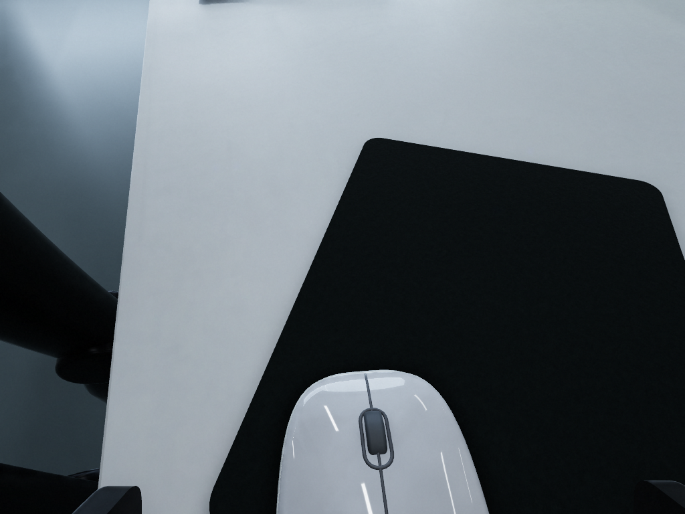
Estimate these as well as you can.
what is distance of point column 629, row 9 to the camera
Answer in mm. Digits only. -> 376
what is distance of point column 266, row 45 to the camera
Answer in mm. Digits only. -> 322
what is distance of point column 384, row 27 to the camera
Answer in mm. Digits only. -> 347
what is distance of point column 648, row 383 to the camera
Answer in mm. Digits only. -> 137
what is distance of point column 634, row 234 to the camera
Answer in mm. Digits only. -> 183
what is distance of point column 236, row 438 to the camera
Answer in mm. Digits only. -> 125
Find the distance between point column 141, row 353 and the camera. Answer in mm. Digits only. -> 146
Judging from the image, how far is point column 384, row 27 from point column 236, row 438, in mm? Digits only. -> 363
